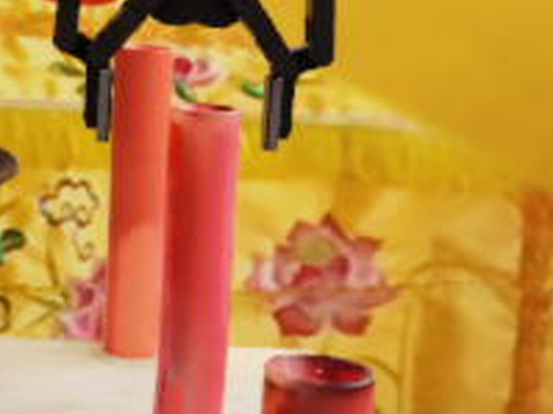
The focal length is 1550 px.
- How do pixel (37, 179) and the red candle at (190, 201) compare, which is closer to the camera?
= red candle at (190, 201)
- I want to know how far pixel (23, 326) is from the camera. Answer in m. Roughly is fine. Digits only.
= 1.3
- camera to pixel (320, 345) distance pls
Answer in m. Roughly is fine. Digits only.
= 1.3
